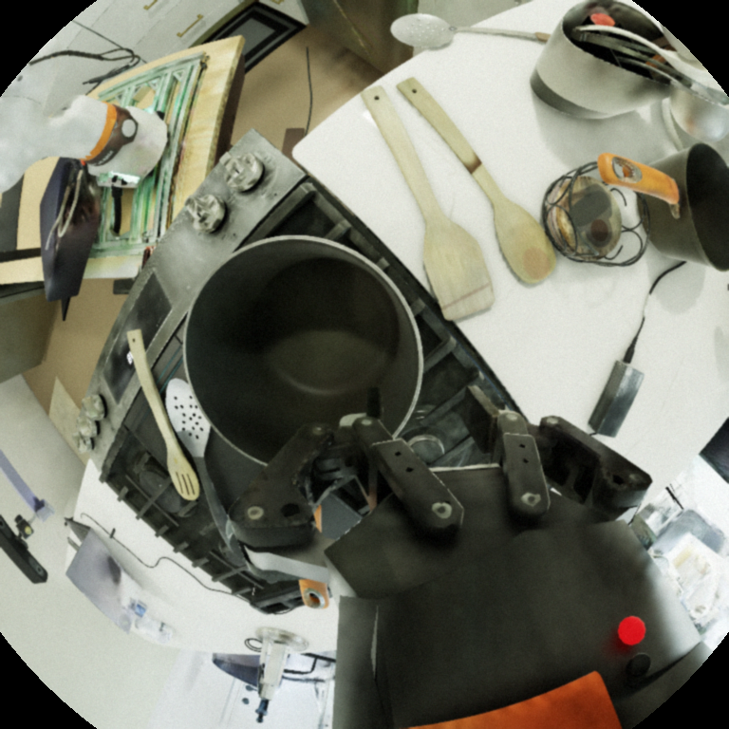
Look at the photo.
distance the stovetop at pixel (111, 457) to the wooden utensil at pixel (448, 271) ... 681 millimeters.
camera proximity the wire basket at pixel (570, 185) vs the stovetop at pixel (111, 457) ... The wire basket.
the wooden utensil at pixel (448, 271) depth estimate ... 333 millimeters.
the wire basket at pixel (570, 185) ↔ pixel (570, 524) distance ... 308 millimeters.
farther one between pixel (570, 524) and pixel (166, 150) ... Pixel (166, 150).
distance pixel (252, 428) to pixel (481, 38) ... 562 millimeters.
